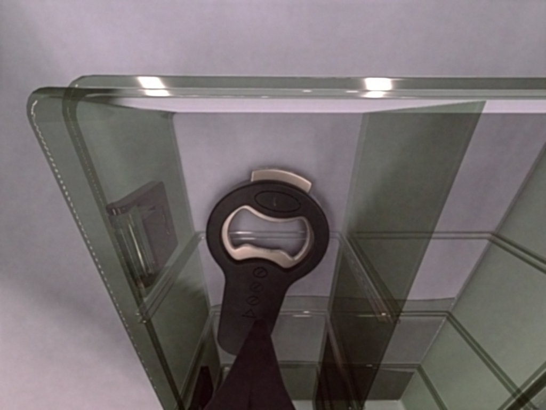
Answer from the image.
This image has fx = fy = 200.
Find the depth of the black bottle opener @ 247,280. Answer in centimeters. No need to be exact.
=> about 8 centimeters
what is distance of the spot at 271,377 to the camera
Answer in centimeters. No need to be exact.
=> about 5 centimeters
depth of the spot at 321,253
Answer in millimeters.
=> about 75 millimeters
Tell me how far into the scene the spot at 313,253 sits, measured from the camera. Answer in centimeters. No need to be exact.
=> about 8 centimeters
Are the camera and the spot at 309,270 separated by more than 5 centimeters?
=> yep
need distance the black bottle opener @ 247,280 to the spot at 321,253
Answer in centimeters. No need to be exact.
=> about 3 centimeters
